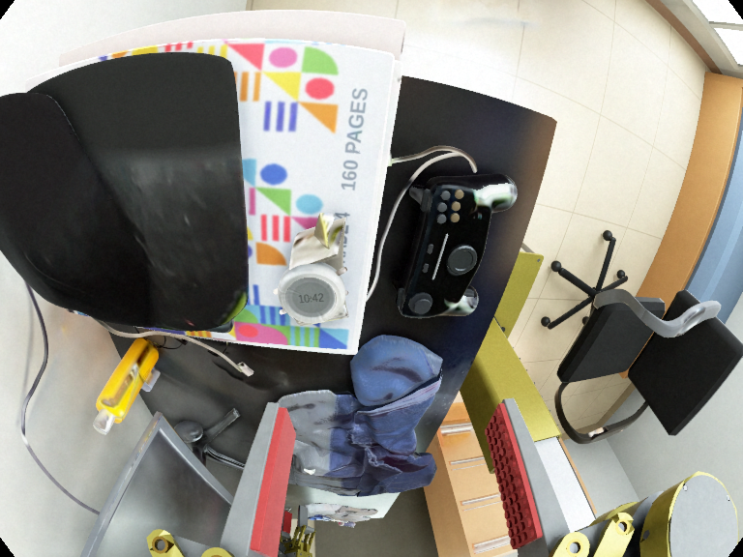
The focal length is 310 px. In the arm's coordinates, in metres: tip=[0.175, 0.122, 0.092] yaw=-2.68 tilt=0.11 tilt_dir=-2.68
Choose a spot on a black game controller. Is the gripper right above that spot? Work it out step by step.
Black game controller: pixel (464, 220)
Where the gripper would land: (364, 262)
Gap right in the image ≈ 0.093 m
Gap up in the image ≈ 0.013 m
Image right, in the arm's axes = (cos(yaw), sin(yaw)) = (cos(-2.68), sin(-2.68)) = (-0.895, -0.445)
Image up, in the arm's axes = (-sin(yaw), cos(yaw)) = (0.445, -0.895)
Move = gap right × image right + gap up × image up = 0.093 × (-0.895, -0.445) + 0.013 × (0.445, -0.895) = (-0.077, -0.053) m
Target = tip + move = (0.175, 0.122) + (-0.077, -0.053) = (0.098, 0.069) m
Distance to move = √((-0.077)² + (-0.053)²) = 0.093 m
Lined up (within 0.02 m)? 0.093 ≥ 0.02, so no
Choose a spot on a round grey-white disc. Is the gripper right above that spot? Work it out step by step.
Round grey-white disc: pixel (303, 297)
Where the gripper would land: (364, 262)
Gap right in the image ≈ -0.040 m
Gap up in the image ≈ 0.007 m, after correcting for the viewing angle (in raw pixels, the point is below the landing spot)
Image right, in the arm's axes = (cos(yaw), sin(yaw)) = (cos(-2.68), sin(-2.68)) = (-0.895, -0.445)
Image up, in the arm's axes = (-sin(yaw), cos(yaw)) = (0.445, -0.895)
Move = gap right × image right + gap up × image up = -0.040 × (-0.895, -0.445) + 0.007 × (0.445, -0.895) = (0.039, 0.012) m
Target = tip + move = (0.175, 0.122) + (0.039, 0.012) = (0.214, 0.134) m
Distance to move = √(0.039² + 0.012²) = 0.041 m
Lined up (within 0.02 m)? 0.041 ≥ 0.02, so no
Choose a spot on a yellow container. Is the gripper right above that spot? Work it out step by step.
Yellow container: pixel (140, 358)
Where the gripper would land: (364, 262)
Gap right in the image ≈ -0.292 m
Gap up in the image ≈ -0.146 m
Image right, in the arm's axes = (cos(yaw), sin(yaw)) = (cos(-2.68), sin(-2.68)) = (-0.895, -0.445)
Image up, in the arm's axes = (-sin(yaw), cos(yaw)) = (0.445, -0.895)
Move = gap right × image right + gap up × image up = -0.292 × (-0.895, -0.445) + (-0.146) × (0.445, -0.895) = (0.196, 0.261) m
Target = tip + move = (0.175, 0.122) + (0.196, 0.261) = (0.371, 0.383) m
Distance to move = √(0.196² + 0.261²) = 0.326 m
Lined up (within 0.02 m)? 0.326 ≥ 0.02, so no
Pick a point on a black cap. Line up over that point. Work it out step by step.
Black cap: pixel (41, 208)
Where the gripper would land: (364, 262)
Gap right in the image ≈ -0.210 m
Gap up in the image ≈ 0.088 m
Image right, in the arm's axes = (cos(yaw), sin(yaw)) = (cos(-2.68), sin(-2.68)) = (-0.895, -0.445)
Image up, in the arm's axes = (-sin(yaw), cos(yaw)) = (0.445, -0.895)
Move = gap right × image right + gap up × image up = -0.210 × (-0.895, -0.445) + 0.088 × (0.445, -0.895) = (0.227, 0.015) m
Target = tip + move = (0.175, 0.122) + (0.227, 0.015) = (0.402, 0.137) m
Distance to move = √(0.227² + 0.015²) = 0.227 m
Lined up to begin with (within 0.02 m)? 0.227 ≥ 0.02, so no
